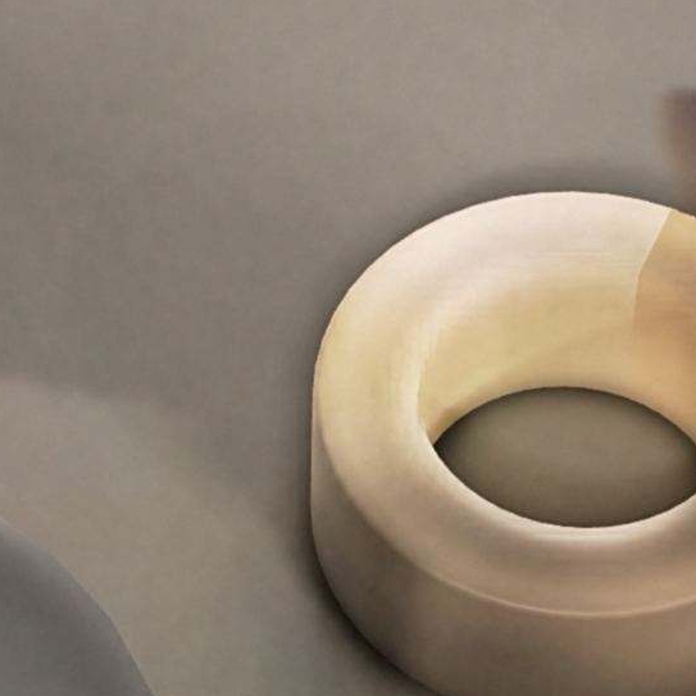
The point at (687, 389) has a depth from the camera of 528 millimeters.
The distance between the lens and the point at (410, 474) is 500 millimeters.
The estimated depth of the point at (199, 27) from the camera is 572 millimeters.
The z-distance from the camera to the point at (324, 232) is 552 millimeters.
